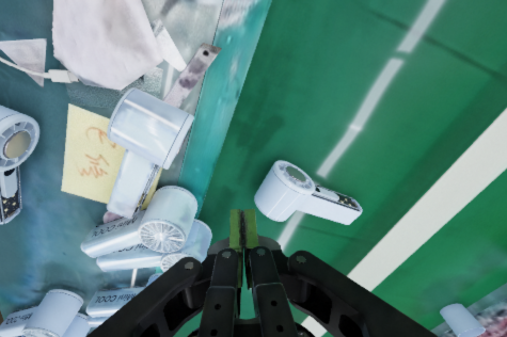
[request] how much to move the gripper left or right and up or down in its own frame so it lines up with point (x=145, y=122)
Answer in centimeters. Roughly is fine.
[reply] The alignment correction needed for point (x=145, y=122) in the gripper's frame is 8 cm left and 6 cm up.
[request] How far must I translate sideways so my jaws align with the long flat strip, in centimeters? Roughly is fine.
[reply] Close to 4 cm left.
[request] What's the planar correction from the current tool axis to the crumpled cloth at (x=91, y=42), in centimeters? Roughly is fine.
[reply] The gripper should go 13 cm left and 12 cm up.
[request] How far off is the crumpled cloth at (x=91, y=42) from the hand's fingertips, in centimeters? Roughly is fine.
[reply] About 20 cm.
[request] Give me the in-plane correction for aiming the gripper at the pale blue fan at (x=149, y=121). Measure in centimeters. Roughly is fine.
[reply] 8 cm left and 6 cm up.
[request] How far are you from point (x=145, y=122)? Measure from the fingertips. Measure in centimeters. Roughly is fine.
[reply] Approximately 12 cm.
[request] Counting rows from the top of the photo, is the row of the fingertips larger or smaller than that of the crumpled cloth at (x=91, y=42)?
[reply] The row number is larger for the fingertips.
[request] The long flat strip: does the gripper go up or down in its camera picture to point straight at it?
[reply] In the picture, up.
